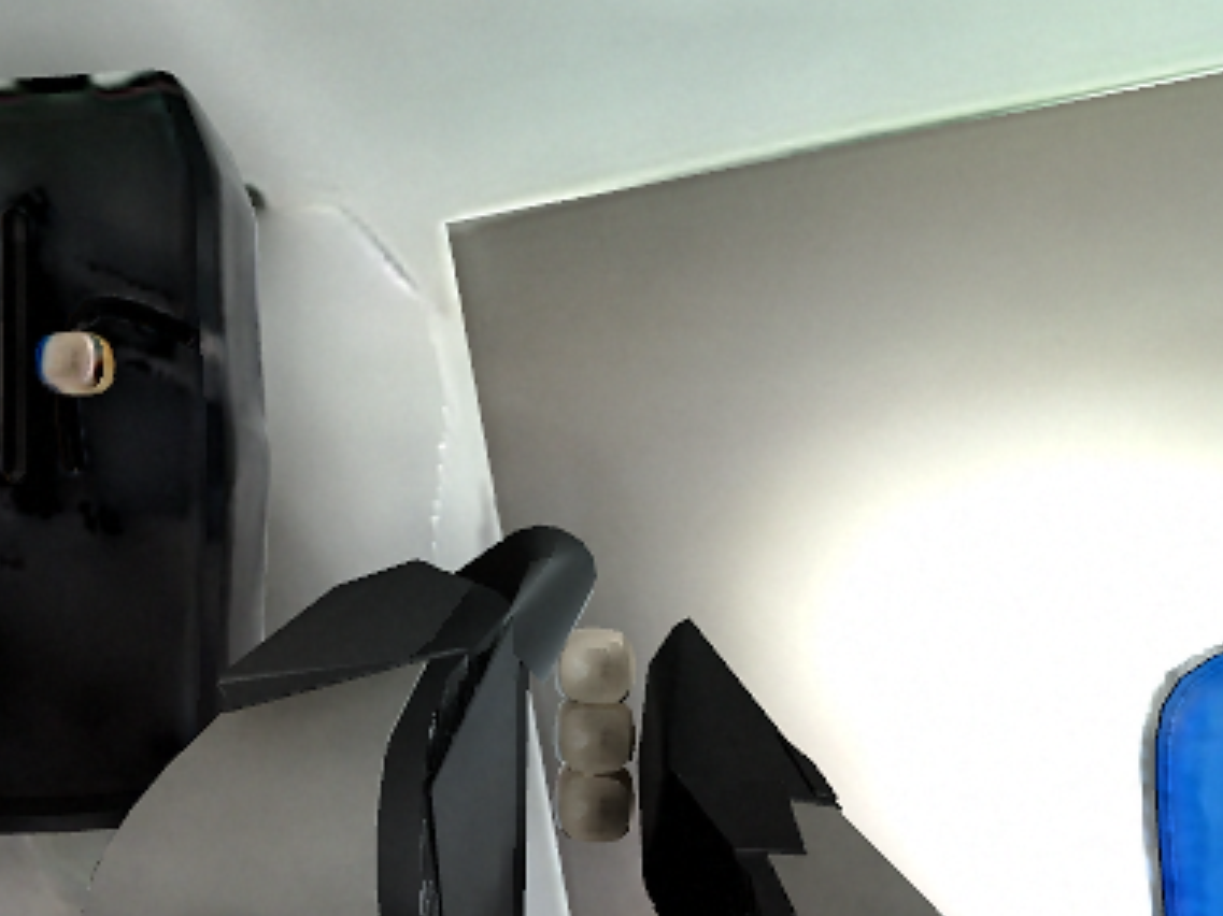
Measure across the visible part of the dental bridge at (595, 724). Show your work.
Real span ~ 2.5 cm
Edge pixels: (595, 628), (595, 841)
Span in the image = 841 - 628 = 213 px
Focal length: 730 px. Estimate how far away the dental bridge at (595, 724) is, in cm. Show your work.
Distance from the camera = focal length * real span / span in the image = 730 * 2.5 / 213 = 8.6 cm
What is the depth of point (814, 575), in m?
0.123
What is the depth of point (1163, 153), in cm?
12.1
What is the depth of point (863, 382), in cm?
12.3
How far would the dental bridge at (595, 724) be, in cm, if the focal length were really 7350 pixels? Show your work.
Distance from the camera = focal length * real span / span in the image = 7350 * 2.5 / 213 = 86.3 cm
